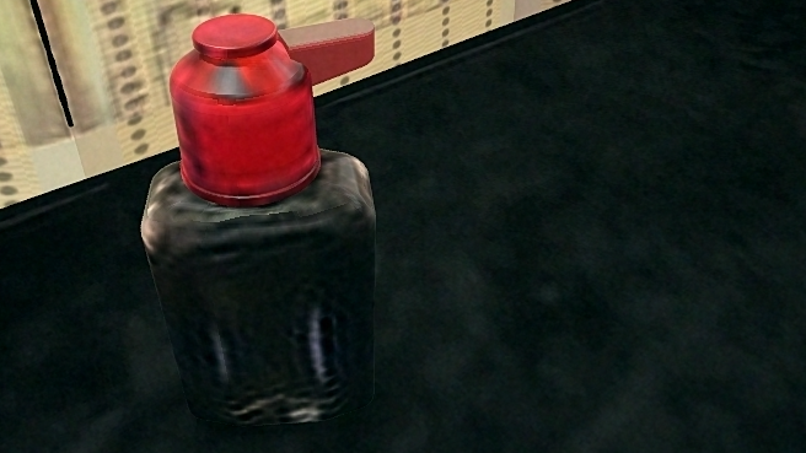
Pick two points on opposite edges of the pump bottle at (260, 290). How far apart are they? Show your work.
True size ≈ 4.8 cm
Opposite edges: (158, 299), (375, 280)
Size in the image = √((375 − 158)² + (299 − 280)²) = 218 px
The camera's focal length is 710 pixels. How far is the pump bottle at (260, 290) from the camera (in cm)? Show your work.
Distance from the camera = focal length × true size / size in the image = 710 × 4.8 / 218 = 15.6 cm
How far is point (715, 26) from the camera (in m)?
0.365
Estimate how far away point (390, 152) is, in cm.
28.4
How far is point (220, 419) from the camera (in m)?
0.180
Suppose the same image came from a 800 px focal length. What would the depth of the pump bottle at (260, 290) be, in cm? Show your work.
Distance from the camera = focal length × true size / size in the image = 800 × 4.8 / 218 = 17.6 cm
